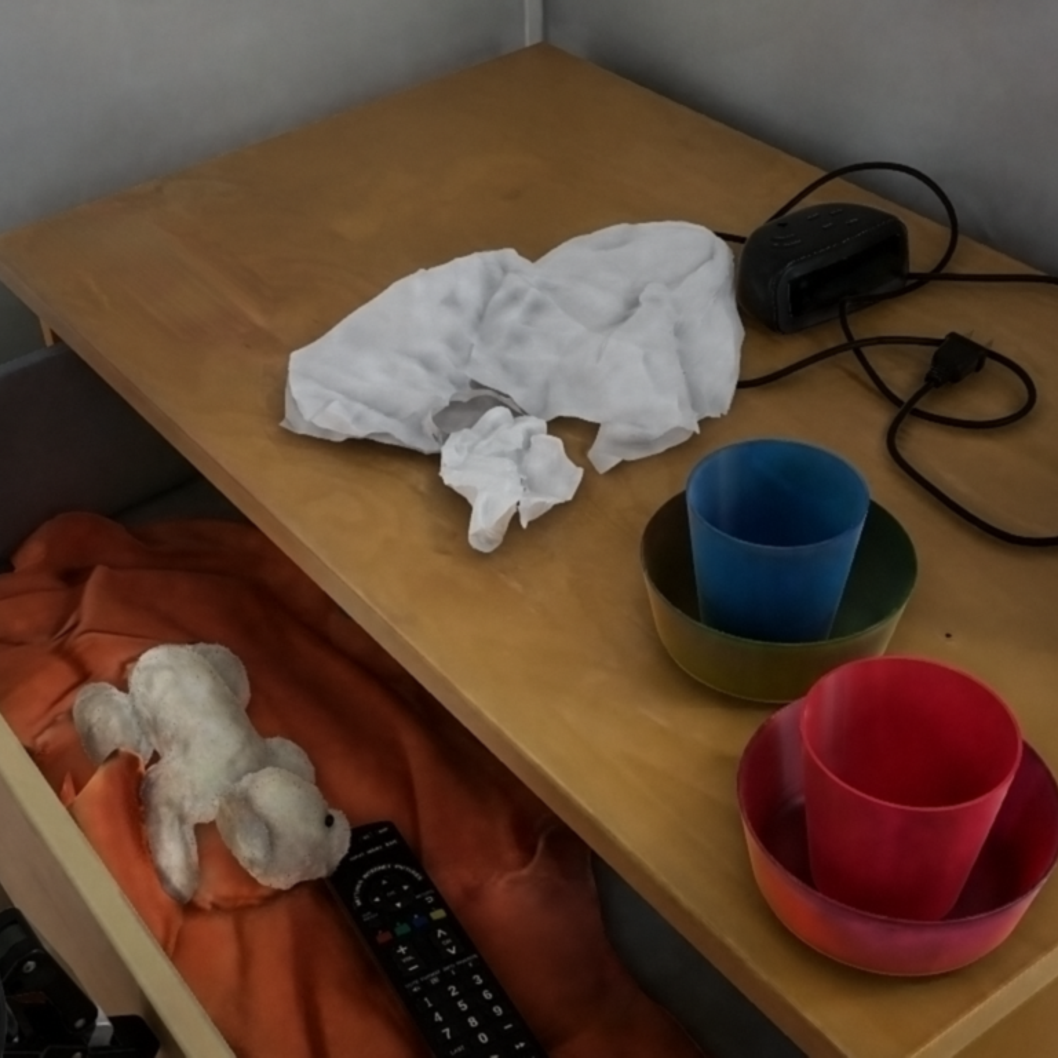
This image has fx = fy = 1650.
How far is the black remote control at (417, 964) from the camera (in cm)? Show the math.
Physical span ~ 5.1 cm
Edge pixels: (387, 984), (466, 932)
Span in pixels = sqrt((466 - 387)**2 + (984 - 932)**2) = 95 px
Depth = focal length * physical span / span in pixels = 1650 * 5.1 / 95 = 88.6 cm
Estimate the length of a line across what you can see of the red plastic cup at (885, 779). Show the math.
Physical span ~ 7.1 cm
Edge pixels: (801, 742), (990, 826)
Span in pixels = sqrt((990 - 801)**2 + (826 - 742)**2) = 207 px
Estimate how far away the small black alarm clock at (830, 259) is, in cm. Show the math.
Physical span ~ 10.5 cm
Edge pixels: (737, 293), (907, 232)
Span in pixels = sqrt((907 - 737)**2 + (293 - 232)**2) = 181 px
Depth = focal length * physical span / span in pixels = 1650 * 10.5 / 181 = 95.7 cm
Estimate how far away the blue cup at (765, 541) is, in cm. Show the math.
Physical span ~ 6.9 cm
Edge pixels: (691, 541), (857, 541)
Span in pixels = 857 - 691 = 166 px
Depth = focal length * physical span / span in pixels = 1650 * 6.9 / 166 = 68.6 cm
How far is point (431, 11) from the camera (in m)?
1.326
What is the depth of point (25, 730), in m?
1.001
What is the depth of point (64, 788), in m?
0.951
